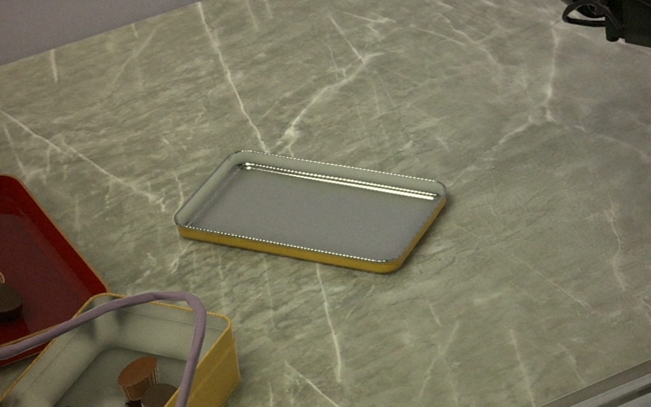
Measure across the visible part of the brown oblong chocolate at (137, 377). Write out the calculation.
Physical size ~ 3.5 cm
Endpoints: (122, 392), (156, 360)
Apparent size = sqrt((156 - 122)**2 + (392 - 360)**2) = 47 px
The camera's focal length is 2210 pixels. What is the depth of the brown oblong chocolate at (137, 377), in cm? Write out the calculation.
Distance from the camera = focal length * physical size / apparent size = 2210 * 3.5 / 47 = 164.6 cm
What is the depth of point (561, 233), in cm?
169.6
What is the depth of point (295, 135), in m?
1.858
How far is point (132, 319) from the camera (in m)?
1.597
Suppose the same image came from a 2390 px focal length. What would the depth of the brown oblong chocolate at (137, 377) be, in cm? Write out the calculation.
Distance from the camera = focal length * physical size / apparent size = 2390 * 3.5 / 47 = 178.0 cm
